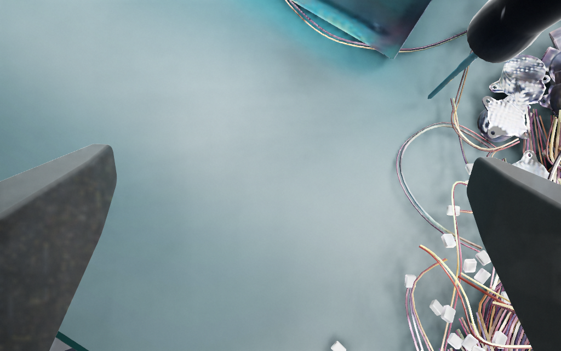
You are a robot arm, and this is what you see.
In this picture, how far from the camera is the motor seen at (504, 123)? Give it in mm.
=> 284 mm or so.
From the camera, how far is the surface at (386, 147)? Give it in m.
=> 0.292 m.
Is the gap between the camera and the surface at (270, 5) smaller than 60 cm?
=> Yes
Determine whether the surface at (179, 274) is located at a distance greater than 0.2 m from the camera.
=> Yes
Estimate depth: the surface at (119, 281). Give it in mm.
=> Around 264 mm.
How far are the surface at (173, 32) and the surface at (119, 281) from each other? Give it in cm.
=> I get 16.0 cm.
